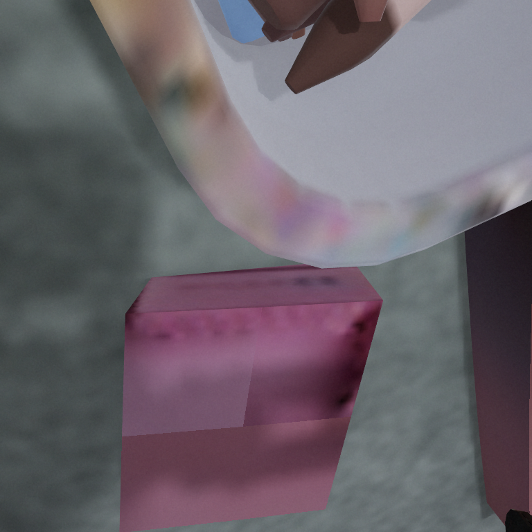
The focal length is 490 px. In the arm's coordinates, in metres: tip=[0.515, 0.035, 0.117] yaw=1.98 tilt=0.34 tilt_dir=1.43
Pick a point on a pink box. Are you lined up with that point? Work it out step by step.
Pink box: at (261, 423)
Where the gripper would land: (213, 380)
Gap right in the picture ≈ 0.012 m
Gap up in the picture ≈ -0.016 m
Picture right, in the arm's axes = (cos(yaw), sin(yaw)) = (cos(1.98), sin(1.98)) = (-0.398, 0.917)
Picture up, in the arm's axes = (-sin(yaw), cos(yaw)) = (-0.917, -0.398)
Move = gap right × picture right + gap up × picture up = 0.012 × (-0.398, 0.917) + (-0.016) × (-0.917, -0.398) = (0.010, 0.017) m
New position = tip + move = (0.515, 0.035) + (0.010, 0.017) = (0.525, 0.052) m
Distance to move = √(0.010² + 0.017²) = 0.01972 m
Lined up (within 0.02 m)? 0.01972 < 0.02, so yes
